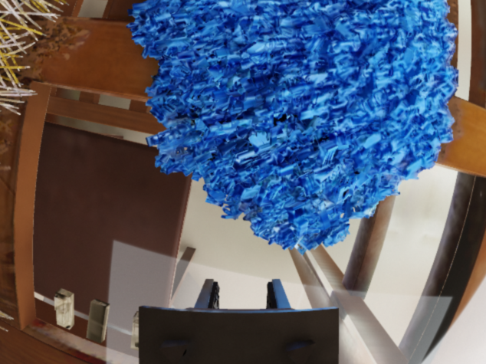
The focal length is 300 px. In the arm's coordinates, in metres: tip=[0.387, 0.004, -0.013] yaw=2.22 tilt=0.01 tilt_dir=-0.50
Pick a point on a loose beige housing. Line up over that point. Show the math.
Loose beige housing: at (100, 329)
Where the gripper would land: (243, 278)
Gap right in the picture ≈ -0.092 m
Gap up in the picture ≈ -0.040 m
Picture right, in the arm's axes = (cos(yaw), sin(yaw)) = (cos(2.22), sin(2.22)) = (-0.605, 0.797)
Picture up, in the arm's axes = (-sin(yaw), cos(yaw)) = (-0.797, -0.605)
Move = gap right * picture right + gap up * picture up = -0.092 * (-0.605, 0.797) + (-0.040) * (-0.797, -0.605) = (0.088, -0.049) m
Target = tip + move = (0.387, 0.004) + (0.088, -0.049) = (0.475, -0.045) m
Length of the move = sqrt(0.088^2 + (-0.049)^2) = 0.101 m
Lined up before moving (within 0.02 m)? 0.101 >= 0.02, so no
